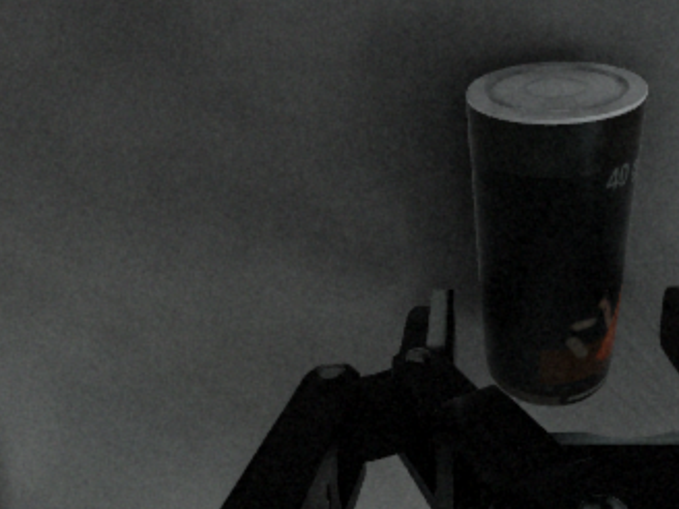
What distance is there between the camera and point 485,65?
0.131 metres

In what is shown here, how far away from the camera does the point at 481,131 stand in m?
0.109

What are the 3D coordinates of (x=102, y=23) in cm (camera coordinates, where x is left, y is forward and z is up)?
(5.7, 14.8, 5.9)

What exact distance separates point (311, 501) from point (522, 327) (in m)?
0.071

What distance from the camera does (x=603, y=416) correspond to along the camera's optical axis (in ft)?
0.657

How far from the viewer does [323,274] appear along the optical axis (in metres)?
0.182

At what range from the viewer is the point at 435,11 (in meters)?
0.126

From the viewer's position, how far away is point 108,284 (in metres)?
0.202

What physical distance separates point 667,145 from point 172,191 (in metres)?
0.148

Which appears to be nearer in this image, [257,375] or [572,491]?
[572,491]

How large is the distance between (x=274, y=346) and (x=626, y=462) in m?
0.146

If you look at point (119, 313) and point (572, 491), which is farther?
point (119, 313)

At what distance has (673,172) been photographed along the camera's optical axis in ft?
0.443

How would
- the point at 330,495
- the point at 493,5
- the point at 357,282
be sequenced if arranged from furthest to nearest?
the point at 357,282
the point at 493,5
the point at 330,495

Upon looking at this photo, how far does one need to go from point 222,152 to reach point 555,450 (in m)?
0.124

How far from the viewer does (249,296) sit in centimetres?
19.4

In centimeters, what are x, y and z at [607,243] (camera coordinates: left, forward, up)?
(-6.3, 11.2, 0.3)
